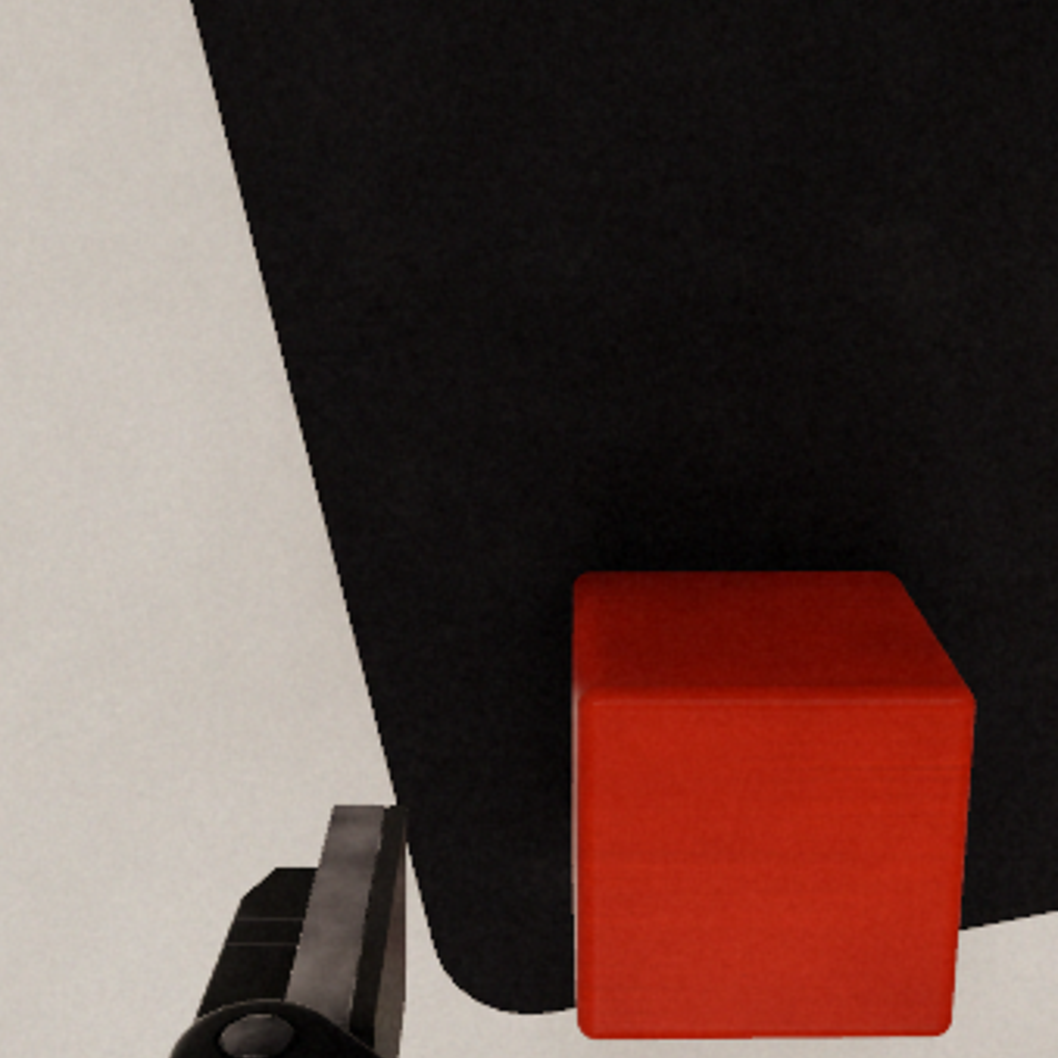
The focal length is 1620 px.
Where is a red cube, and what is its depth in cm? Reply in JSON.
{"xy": [797, 866], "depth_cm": 20.3}
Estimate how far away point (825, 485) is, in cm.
24.2
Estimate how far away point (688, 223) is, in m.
0.231
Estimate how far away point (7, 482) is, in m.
0.241
